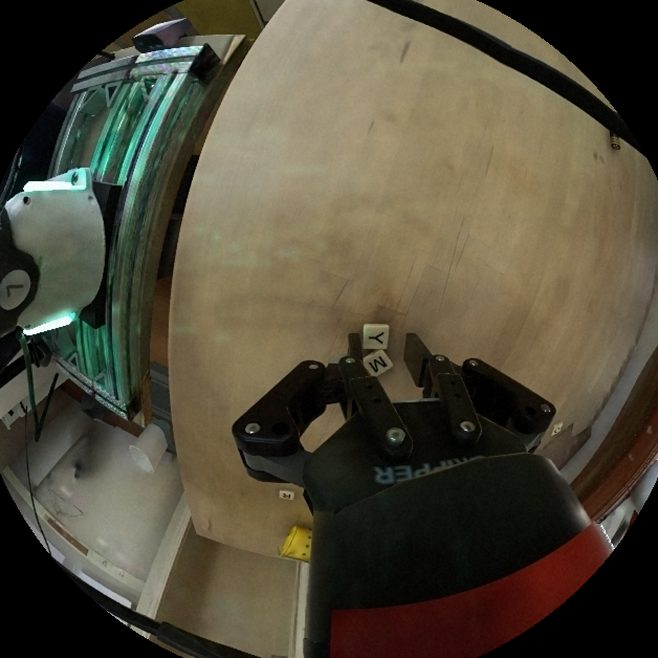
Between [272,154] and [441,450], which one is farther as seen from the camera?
[272,154]

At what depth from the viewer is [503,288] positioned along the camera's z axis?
16.8 centimetres

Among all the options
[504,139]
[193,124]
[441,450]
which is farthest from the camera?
[193,124]

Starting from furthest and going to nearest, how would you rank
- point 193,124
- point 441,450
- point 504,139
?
point 193,124 > point 504,139 > point 441,450

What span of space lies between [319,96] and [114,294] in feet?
0.92

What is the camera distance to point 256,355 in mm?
194

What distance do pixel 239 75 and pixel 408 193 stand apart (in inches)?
6.46

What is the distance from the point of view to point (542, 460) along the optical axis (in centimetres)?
3.4

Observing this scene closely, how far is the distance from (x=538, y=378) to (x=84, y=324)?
576 mm

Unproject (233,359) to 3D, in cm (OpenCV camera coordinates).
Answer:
(-8.0, 2.6, 19.6)

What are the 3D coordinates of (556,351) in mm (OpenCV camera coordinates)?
(247, 24, 188)

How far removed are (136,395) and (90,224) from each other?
0.26 meters

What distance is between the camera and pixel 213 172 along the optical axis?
0.14 m

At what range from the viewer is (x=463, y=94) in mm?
110

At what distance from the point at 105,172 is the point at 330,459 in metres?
0.35

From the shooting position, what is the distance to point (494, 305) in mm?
174

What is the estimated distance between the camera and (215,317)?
0.18 m

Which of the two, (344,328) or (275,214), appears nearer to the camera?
(275,214)

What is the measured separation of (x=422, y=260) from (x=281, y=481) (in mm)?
160

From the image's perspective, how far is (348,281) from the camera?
0.17 m

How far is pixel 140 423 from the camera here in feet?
1.09

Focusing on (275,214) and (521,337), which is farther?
(521,337)

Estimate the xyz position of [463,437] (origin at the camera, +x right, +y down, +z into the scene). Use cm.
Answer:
(4.3, 3.5, 6.6)
